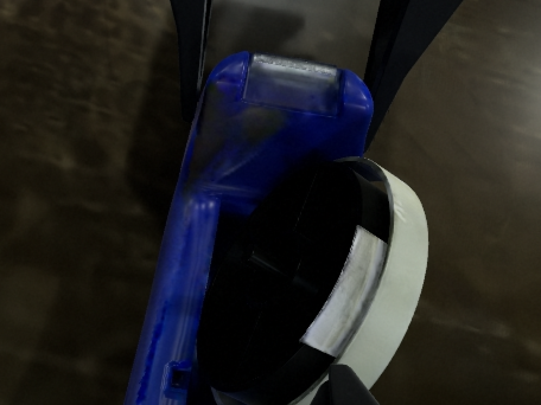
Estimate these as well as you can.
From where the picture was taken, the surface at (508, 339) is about 32 cm away.
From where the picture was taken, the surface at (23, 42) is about 32 cm away.
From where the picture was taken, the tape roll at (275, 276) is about 21 cm away.
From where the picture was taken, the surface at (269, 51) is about 33 cm away.
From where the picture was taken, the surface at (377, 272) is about 19 cm away.
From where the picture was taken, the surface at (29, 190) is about 31 cm away.
